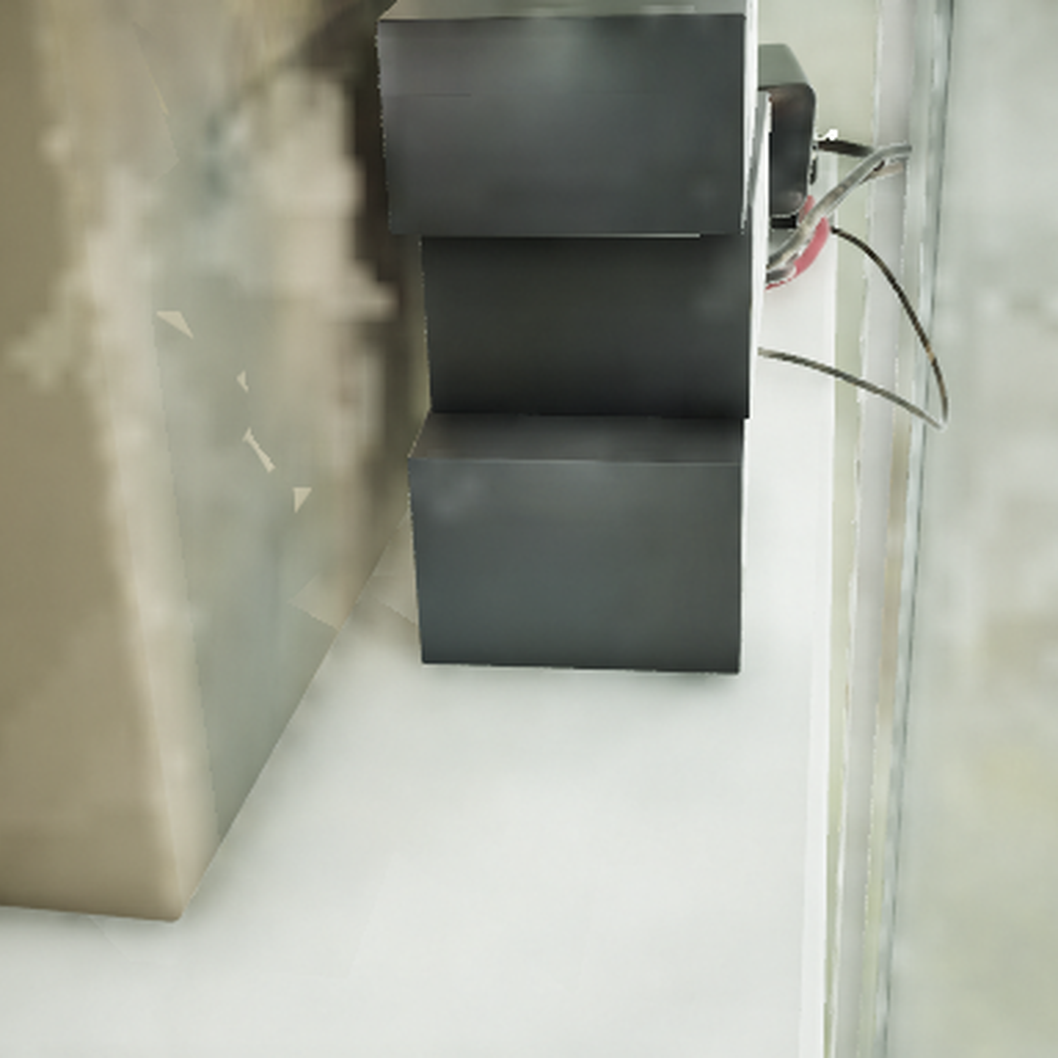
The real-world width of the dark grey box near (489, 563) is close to 7.4 cm.
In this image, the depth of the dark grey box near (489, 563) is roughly 42.2 cm.
